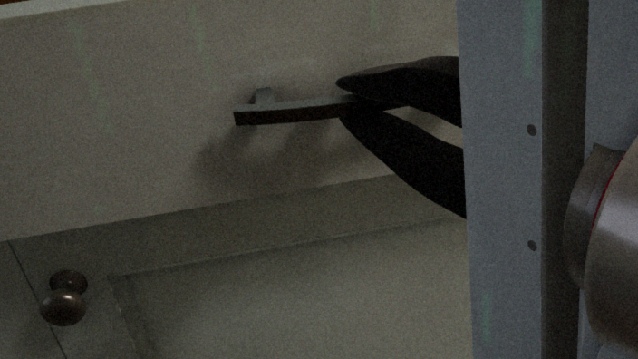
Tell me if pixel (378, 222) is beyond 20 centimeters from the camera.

yes

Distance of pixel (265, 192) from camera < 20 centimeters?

no

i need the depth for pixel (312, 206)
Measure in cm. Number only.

47.3

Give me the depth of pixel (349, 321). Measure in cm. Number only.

55.9

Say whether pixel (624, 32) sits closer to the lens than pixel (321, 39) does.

yes

